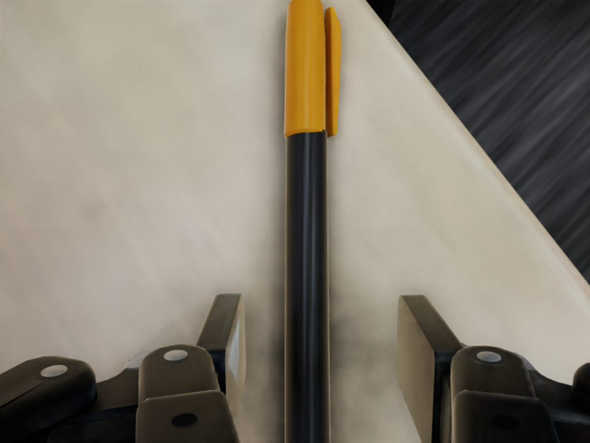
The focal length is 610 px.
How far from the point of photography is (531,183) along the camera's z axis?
117.7 cm

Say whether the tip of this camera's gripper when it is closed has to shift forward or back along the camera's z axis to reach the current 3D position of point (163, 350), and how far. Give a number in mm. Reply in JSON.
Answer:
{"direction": "back", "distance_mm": 46}

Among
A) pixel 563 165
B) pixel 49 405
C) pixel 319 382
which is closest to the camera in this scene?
pixel 49 405

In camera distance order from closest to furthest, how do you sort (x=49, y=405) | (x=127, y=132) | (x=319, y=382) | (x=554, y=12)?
(x=49, y=405) < (x=319, y=382) < (x=127, y=132) < (x=554, y=12)

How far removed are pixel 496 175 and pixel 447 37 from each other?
1.164 metres

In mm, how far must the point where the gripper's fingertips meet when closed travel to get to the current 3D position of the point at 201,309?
33

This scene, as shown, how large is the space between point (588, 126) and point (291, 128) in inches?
47.41

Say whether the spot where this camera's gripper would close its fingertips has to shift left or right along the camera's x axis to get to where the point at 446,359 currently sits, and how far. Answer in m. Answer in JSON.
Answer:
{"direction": "right", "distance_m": 0.021}

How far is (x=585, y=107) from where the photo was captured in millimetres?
1214

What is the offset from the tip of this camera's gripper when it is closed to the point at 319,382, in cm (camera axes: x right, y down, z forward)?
(0.0, 1.2, -0.2)

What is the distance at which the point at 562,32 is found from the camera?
1.252m

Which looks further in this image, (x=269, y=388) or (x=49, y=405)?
(x=269, y=388)

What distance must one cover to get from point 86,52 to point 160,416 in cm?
13.3

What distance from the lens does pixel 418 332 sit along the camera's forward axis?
0.408 ft

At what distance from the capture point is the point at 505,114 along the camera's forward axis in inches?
47.62

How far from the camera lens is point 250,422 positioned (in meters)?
0.155

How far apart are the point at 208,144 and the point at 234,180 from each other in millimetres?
13

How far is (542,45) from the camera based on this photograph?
4.084ft

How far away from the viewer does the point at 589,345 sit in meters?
0.160

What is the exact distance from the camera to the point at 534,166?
1.185 metres

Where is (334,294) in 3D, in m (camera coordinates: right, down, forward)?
(0.010, 0.019, 0.162)

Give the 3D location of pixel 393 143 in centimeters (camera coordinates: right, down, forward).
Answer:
(2.8, -2.2, 17.2)

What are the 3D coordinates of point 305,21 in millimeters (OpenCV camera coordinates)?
(3, -55, 167)

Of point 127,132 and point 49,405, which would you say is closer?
point 49,405

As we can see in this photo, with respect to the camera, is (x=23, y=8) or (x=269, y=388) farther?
(x=23, y=8)

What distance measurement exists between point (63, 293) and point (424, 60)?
1.173 m

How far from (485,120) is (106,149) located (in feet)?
3.724
